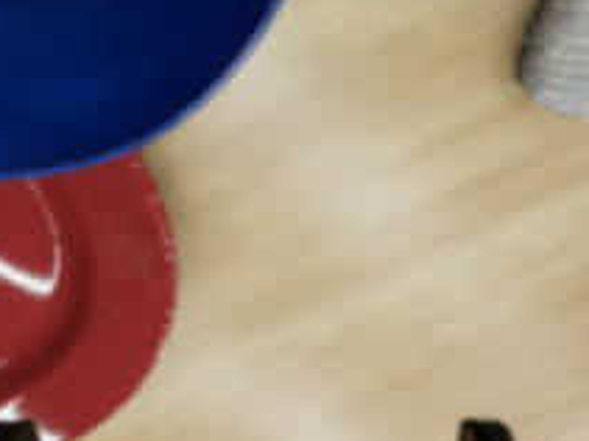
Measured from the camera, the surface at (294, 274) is 11.6 inches away.
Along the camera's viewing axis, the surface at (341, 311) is 12.2 inches out.
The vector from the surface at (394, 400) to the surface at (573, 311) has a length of 4.4 inches.
